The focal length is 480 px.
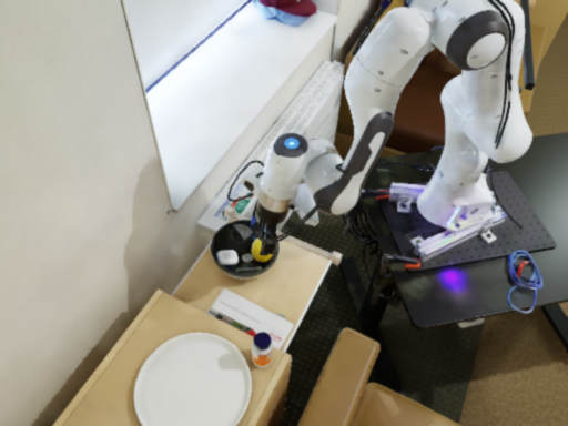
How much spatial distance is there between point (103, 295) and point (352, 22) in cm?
177.5

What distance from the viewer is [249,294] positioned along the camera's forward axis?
1306mm

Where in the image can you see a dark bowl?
(243,275)

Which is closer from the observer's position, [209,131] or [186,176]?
[186,176]

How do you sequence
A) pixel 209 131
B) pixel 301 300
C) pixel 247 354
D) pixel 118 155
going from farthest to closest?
pixel 209 131, pixel 301 300, pixel 247 354, pixel 118 155

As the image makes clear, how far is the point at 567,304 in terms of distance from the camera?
2.123m

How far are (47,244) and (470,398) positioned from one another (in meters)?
1.627

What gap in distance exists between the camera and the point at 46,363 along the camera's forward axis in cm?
111.3

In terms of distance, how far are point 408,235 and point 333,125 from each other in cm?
100.3

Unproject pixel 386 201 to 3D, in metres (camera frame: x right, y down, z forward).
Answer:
(0.314, -0.036, 1.462)

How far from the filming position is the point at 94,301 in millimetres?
1202

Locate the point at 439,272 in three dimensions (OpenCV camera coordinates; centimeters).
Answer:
(43.1, 16.4, 132.3)

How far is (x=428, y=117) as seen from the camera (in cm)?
220.8

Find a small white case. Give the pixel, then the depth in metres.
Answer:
[229, 257], 1.321 metres

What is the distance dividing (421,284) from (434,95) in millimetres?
1312

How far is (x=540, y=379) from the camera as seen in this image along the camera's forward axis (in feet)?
6.253

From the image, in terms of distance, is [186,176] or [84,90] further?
[186,176]

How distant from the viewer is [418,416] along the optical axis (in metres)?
1.346

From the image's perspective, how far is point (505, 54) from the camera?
89.3 centimetres
